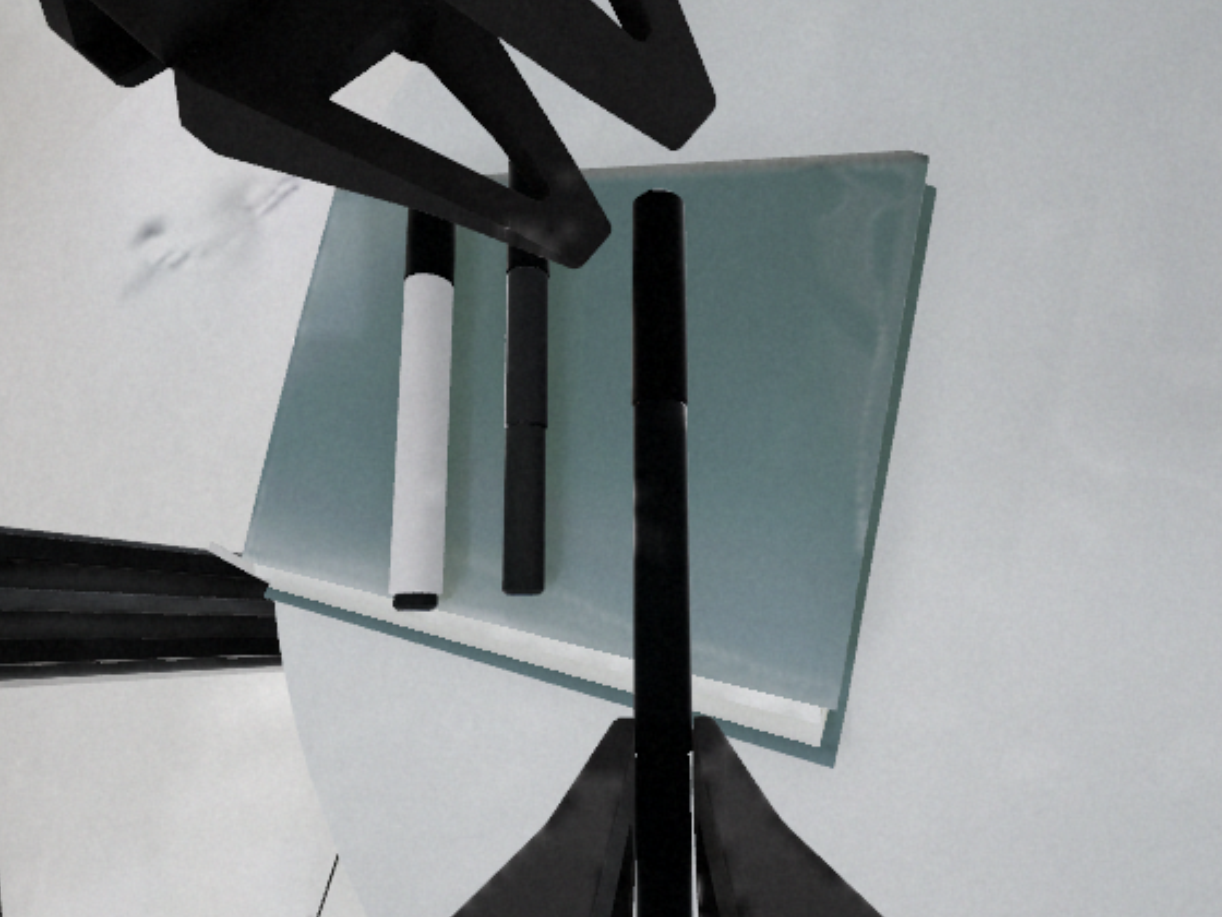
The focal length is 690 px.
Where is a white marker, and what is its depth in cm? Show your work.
Position in the image: (435, 337)
Endpoints: (414, 610), (429, 275)
Apparent span = √((429 − 414)² + (610 − 275)²) = 335 px
True span ≈ 10.5 cm
Distance from the camera = focal length × true span ÷ apparent span = 690 × 10.5 ÷ 335 = 21.6 cm
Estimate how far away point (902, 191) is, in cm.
18.0
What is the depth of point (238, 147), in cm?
13.3
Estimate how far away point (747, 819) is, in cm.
7.6
